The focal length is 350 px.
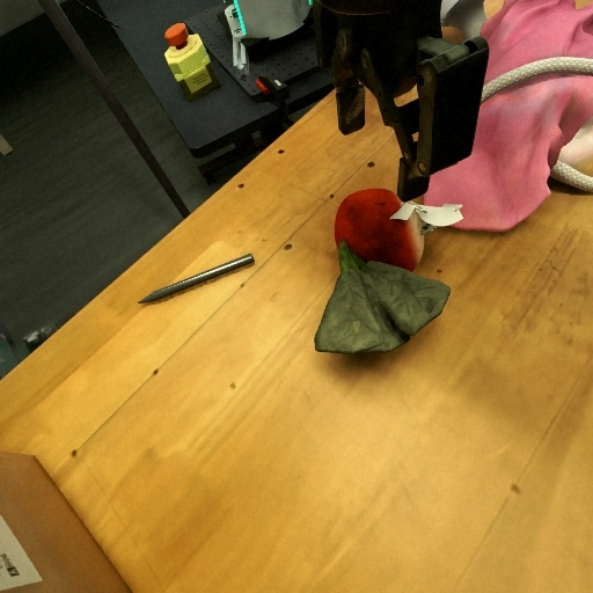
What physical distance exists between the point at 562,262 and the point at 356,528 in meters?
0.306

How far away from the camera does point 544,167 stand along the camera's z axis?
349 millimetres

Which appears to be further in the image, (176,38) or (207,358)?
(176,38)

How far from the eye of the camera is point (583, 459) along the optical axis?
260mm

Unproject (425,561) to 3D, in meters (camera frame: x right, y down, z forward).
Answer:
(0.091, 0.187, 0.248)

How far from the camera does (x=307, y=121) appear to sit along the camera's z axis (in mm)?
523

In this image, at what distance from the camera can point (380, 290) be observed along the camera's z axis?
0.305 metres

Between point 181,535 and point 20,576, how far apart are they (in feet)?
0.364

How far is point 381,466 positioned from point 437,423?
0.190 ft

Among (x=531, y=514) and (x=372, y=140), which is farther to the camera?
(x=372, y=140)

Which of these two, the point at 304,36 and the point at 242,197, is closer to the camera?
the point at 242,197

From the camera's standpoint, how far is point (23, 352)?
153.5 centimetres

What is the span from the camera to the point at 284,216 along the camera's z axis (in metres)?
0.437

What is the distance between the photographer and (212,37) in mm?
811

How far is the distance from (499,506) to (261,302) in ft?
0.879

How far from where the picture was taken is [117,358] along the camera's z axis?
0.380m

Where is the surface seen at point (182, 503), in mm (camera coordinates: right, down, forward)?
(-97, 175, 297)
